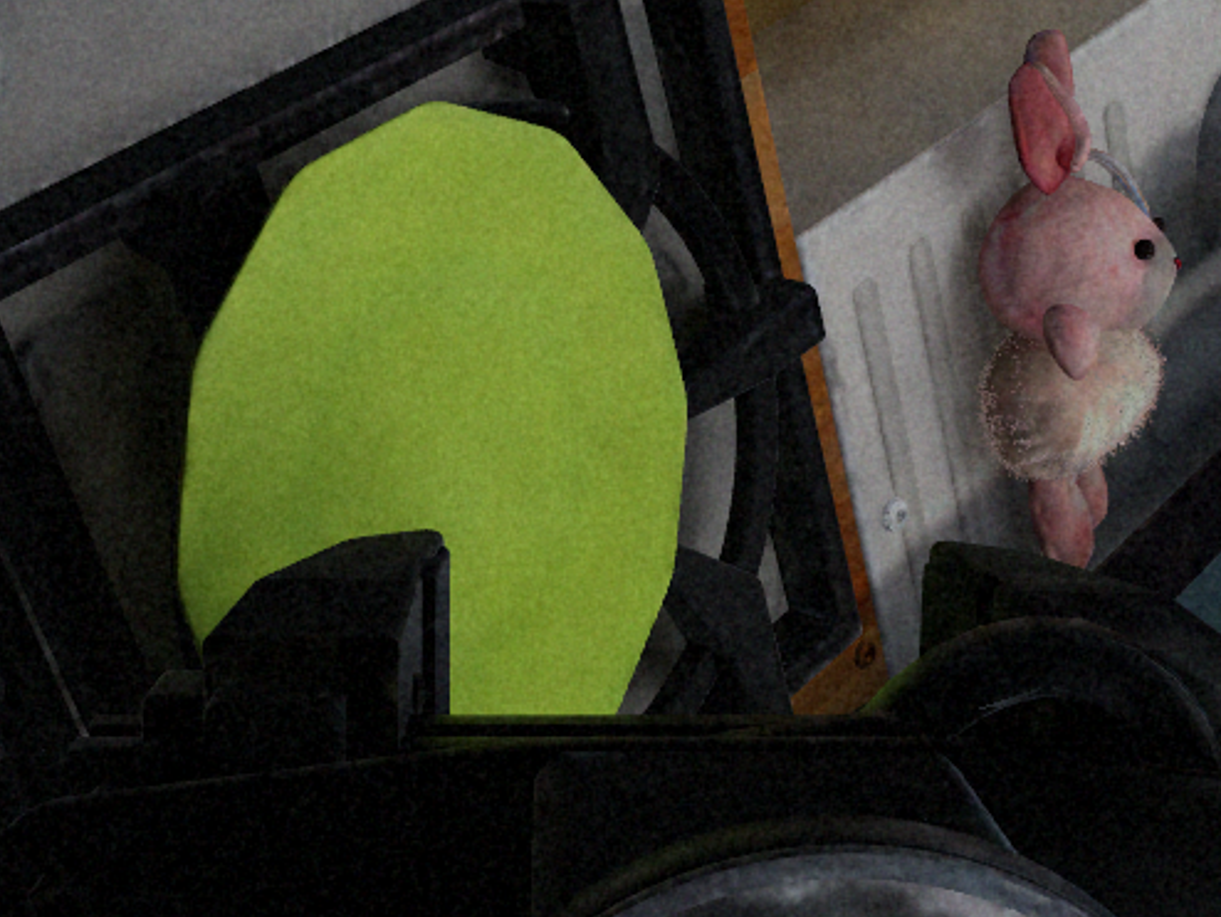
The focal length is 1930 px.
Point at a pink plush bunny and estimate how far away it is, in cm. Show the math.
Pixel: (1073, 334)
Opposite edges: (981, 287), (1158, 310)
Apparent size = sqrt((1158 - 981)**2 + (310 - 287)**2) = 178 px
Real size ~ 3.5 cm
Distance = focal length * real size / apparent size = 1930 * 3.5 / 178 = 37.9 cm
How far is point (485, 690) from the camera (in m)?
0.262
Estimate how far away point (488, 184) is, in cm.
25.1
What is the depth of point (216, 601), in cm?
21.9
